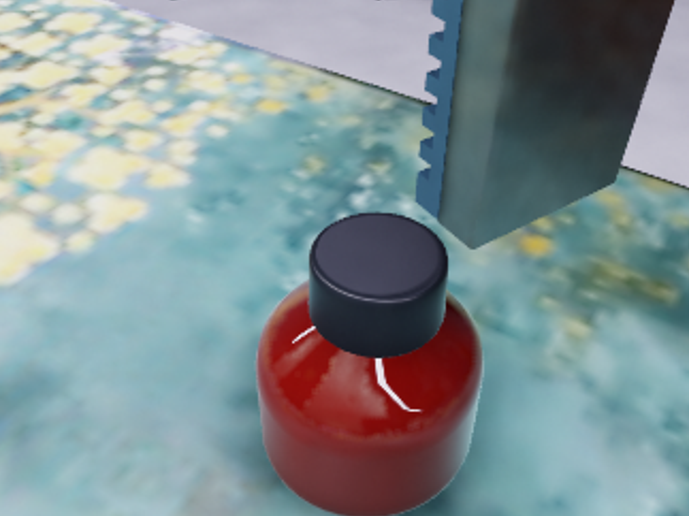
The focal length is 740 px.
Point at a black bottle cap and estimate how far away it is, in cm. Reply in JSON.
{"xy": [378, 259], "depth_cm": 13.1}
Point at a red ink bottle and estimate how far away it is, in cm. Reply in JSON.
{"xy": [387, 457], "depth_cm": 13.2}
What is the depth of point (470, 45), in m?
0.066
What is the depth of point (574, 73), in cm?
7.1
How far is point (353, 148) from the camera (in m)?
0.253
